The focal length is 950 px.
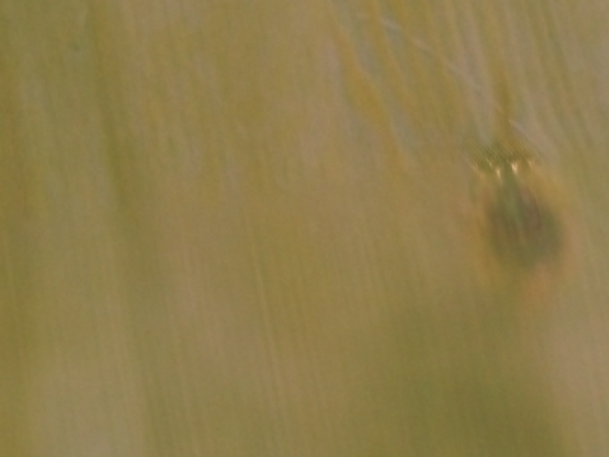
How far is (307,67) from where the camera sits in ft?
0.597

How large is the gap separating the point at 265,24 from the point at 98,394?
0.076m

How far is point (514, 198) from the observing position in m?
0.177

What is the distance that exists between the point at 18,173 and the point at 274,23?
0.183 ft

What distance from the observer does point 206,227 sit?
176 millimetres

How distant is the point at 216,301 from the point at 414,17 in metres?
0.066

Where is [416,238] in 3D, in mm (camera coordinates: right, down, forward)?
(21, 2, 176)

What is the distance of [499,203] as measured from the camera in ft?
0.581

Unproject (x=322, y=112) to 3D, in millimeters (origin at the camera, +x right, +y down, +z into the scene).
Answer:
(3, -22, 180)

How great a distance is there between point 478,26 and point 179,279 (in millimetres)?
75

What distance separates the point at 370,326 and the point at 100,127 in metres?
0.063

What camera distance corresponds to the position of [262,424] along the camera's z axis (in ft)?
0.557

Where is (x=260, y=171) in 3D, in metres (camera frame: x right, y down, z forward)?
(-0.008, -0.011, 0.178)

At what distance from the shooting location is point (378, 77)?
182mm

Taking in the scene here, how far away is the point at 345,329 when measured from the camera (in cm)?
17.3

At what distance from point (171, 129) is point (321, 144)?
0.028 meters

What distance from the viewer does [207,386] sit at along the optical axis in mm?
171

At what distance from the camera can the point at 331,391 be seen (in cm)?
17.1
